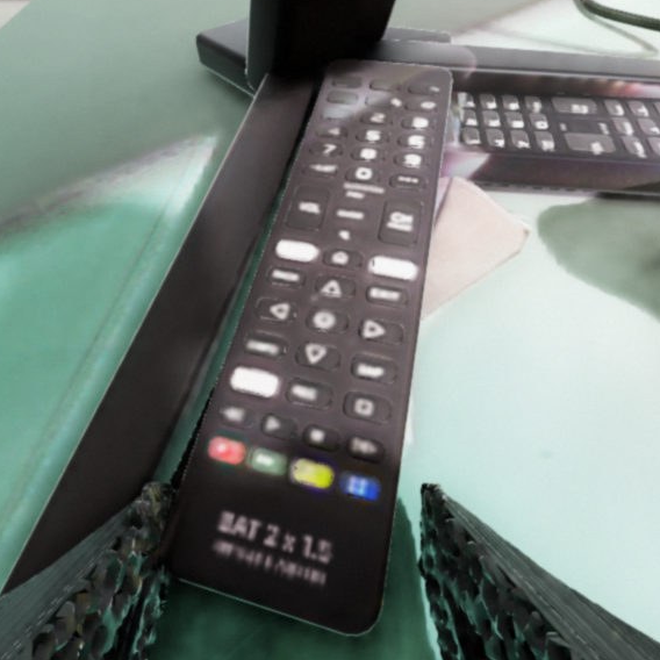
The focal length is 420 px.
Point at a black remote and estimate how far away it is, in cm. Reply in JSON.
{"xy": [351, 206], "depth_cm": 12.4}
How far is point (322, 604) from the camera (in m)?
0.079
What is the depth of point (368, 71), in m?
0.154
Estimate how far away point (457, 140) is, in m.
0.162
